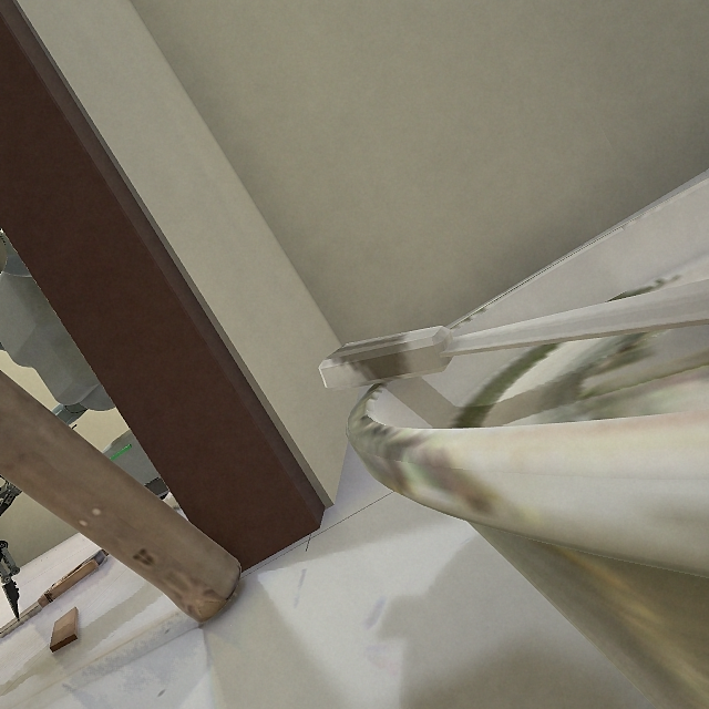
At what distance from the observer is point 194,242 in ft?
1.829

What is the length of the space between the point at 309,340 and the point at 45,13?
67.0cm

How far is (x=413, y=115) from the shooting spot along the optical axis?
1.486 meters

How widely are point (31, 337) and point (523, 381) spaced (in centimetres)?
131.1

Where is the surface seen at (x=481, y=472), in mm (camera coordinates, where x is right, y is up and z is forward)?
(20, -18, 61)

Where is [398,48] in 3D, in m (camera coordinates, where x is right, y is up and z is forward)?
(0.162, 1.137, 1.468)

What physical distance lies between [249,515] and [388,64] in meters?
1.647

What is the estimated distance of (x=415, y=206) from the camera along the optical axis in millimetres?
1514

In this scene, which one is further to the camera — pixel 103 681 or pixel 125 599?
pixel 125 599

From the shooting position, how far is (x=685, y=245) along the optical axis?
197 mm

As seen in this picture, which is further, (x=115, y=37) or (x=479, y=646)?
(x=115, y=37)

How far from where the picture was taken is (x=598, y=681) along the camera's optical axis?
6.13 inches

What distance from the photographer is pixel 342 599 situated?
29.9cm

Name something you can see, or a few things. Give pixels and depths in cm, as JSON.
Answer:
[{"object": "hand saw", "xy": [57, 592], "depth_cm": 92.5}, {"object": "long wooden pole", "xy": [135, 526], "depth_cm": 35.5}, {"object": "short brown wood strip", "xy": [68, 630], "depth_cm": 59.6}]

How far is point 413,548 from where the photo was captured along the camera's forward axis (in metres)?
0.307

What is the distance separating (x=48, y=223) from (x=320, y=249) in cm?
117.2

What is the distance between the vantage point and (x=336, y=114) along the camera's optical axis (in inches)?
59.05

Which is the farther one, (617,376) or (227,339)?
(227,339)
